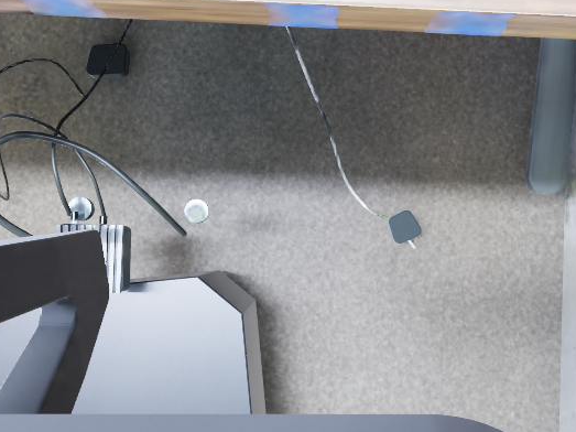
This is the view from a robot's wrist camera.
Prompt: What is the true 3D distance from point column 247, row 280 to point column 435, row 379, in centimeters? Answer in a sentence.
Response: The real-world distance between point column 247, row 280 and point column 435, row 379 is approximately 41.1 cm.

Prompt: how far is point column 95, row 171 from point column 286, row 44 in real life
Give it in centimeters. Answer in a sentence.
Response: The actual distance between point column 286, row 44 and point column 95, row 171 is close to 45.5 cm.

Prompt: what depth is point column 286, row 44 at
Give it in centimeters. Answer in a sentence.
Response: The distance between the camera and point column 286, row 44 comes out to 109.9 cm.

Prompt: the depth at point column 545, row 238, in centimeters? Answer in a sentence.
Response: From the viewpoint of this photo, point column 545, row 238 is 106.1 cm away.

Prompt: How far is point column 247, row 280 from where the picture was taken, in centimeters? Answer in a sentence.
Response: Seen from the camera, point column 247, row 280 lies at a depth of 107.5 cm.

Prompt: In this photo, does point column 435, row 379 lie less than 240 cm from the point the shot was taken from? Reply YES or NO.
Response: YES

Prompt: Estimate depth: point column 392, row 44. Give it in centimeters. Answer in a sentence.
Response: In camera coordinates, point column 392, row 44 has a depth of 109.2 cm.

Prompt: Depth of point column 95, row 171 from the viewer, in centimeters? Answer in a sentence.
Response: The camera is separated from point column 95, row 171 by 109.7 cm.

